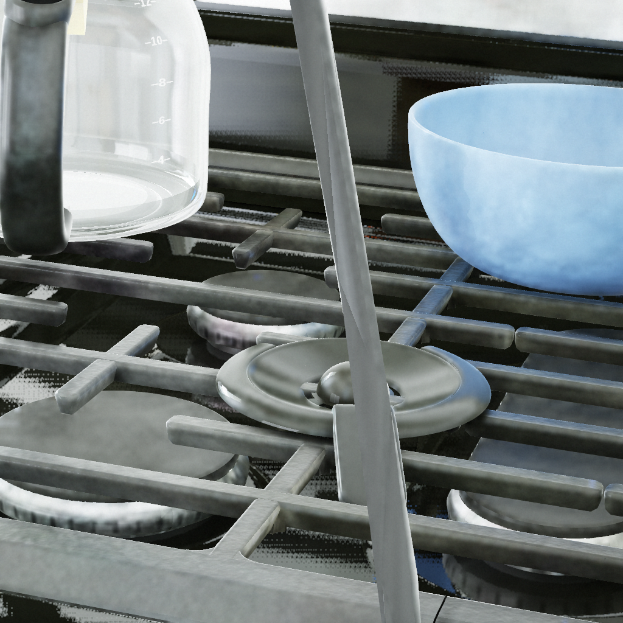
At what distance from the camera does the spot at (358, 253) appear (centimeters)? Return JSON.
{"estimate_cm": 21.0}
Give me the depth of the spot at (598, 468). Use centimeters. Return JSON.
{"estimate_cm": 72.4}
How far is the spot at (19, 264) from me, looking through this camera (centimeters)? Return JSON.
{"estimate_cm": 83.6}
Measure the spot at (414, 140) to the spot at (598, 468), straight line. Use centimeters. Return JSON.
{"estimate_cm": 18.8}
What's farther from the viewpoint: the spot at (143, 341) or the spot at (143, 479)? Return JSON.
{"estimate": "spot at (143, 341)"}
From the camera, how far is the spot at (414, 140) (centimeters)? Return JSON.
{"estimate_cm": 82.9}
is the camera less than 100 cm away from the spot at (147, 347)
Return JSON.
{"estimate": true}
